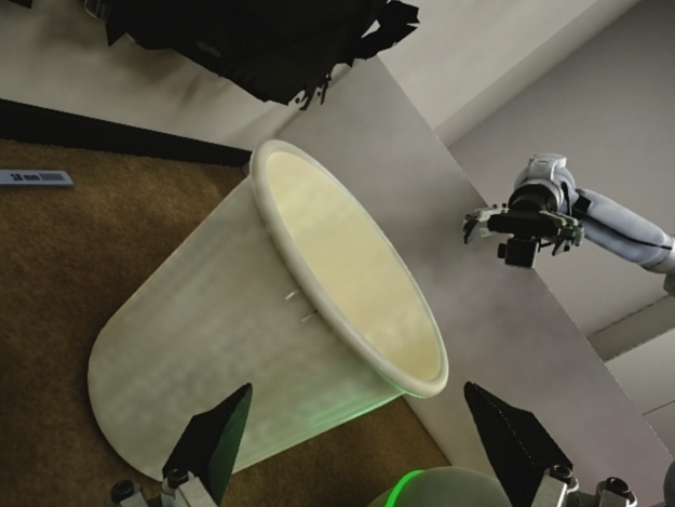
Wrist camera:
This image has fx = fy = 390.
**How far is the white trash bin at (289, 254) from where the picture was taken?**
Somewhere near 24.0 centimetres.

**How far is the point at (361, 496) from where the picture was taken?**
Somewhere near 57.9 centimetres.

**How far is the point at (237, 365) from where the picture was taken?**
Somewhere near 27.9 centimetres.

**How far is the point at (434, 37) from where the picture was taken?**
Somewhere near 100.3 centimetres.

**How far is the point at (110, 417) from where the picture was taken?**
Somewhere near 33.5 centimetres.

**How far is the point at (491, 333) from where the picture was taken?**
Somewhere near 83.2 centimetres.

